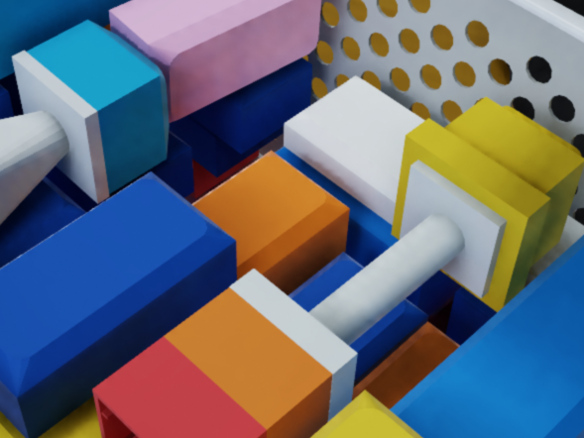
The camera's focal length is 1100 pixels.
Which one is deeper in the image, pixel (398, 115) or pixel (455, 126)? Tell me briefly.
For pixel (455, 126) versus pixel (398, 115), the deeper object is pixel (398, 115).

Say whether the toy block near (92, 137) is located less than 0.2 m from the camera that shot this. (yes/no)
no

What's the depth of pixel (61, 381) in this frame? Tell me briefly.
The depth of pixel (61, 381) is 0.249 m.

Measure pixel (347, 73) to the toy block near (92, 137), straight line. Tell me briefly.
The actual distance between pixel (347, 73) and the toy block near (92, 137) is close to 0.107 m.

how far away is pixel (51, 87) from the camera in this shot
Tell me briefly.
Pixel (51, 87) has a depth from the camera of 0.290 m.

